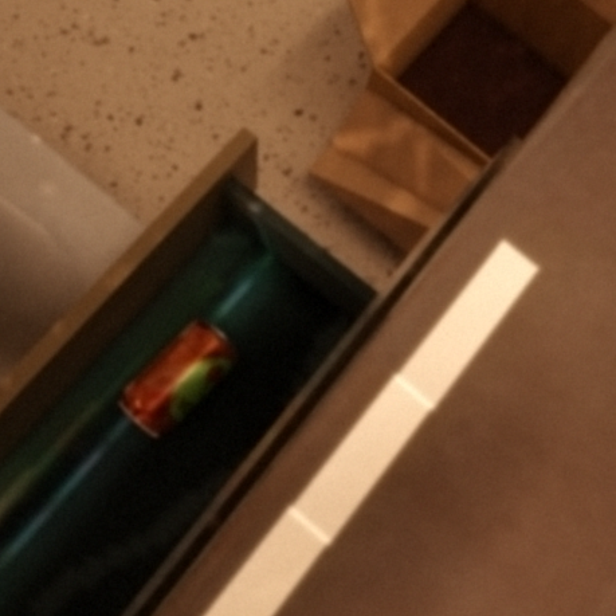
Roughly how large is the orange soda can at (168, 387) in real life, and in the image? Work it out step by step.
Physical size ≈ 12.2 cm
Opposite edges: (135, 421), (223, 334)
Size in the image = √((223 − 135)² + (421 − 334)²) = 124 px
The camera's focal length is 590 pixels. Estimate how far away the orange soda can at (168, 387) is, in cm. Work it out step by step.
Depth = focal length × physical size ÷ size in the image = 590 × 12.2 ÷ 124 = 58.0 cm
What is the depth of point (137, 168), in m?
1.055
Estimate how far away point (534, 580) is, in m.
0.153
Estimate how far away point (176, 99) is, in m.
1.091
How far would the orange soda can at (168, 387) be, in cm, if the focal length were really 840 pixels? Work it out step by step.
Depth = focal length × physical size ÷ size in the image = 840 × 12.2 ÷ 124 = 82.6 cm
